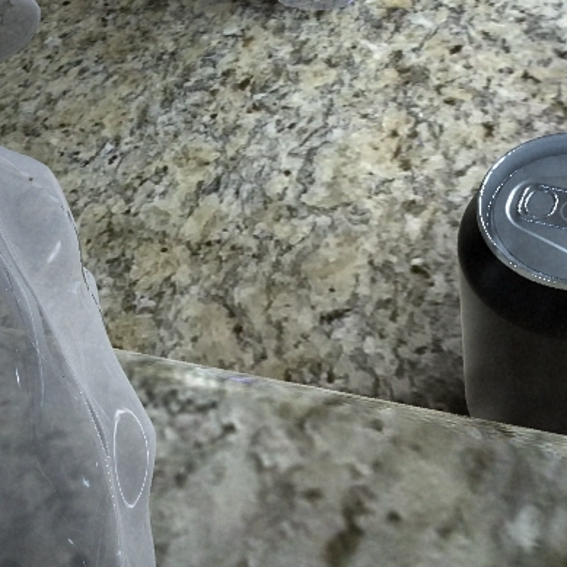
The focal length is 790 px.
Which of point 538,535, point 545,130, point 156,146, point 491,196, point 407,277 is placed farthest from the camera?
point 156,146

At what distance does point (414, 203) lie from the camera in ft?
1.254

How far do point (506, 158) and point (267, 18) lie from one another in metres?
0.302

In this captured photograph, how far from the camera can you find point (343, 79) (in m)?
0.443

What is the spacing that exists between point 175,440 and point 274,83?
29.4 centimetres

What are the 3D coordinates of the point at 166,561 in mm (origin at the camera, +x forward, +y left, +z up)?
(187, 27, -65)

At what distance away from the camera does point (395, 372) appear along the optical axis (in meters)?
0.333

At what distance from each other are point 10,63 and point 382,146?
0.265 meters

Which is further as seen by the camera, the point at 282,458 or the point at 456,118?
the point at 456,118

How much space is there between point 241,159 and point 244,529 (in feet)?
0.876

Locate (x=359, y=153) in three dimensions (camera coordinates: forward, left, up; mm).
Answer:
(408, -39, 67)

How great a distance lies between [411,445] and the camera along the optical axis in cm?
19.0

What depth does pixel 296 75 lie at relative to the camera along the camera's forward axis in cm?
45.4

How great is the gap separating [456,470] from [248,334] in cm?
18.5

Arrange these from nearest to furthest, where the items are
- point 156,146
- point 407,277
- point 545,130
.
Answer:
point 407,277 → point 545,130 → point 156,146

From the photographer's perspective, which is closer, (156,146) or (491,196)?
(491,196)

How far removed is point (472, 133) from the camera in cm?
40.0

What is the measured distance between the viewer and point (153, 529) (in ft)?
0.631

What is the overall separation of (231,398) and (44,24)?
41.5cm

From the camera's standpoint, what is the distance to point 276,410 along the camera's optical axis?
8.00 inches

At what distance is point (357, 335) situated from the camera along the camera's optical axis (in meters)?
0.347

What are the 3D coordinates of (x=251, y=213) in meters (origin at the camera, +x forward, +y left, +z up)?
(0.400, 0.016, 0.035)

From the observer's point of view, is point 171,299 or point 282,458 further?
point 171,299
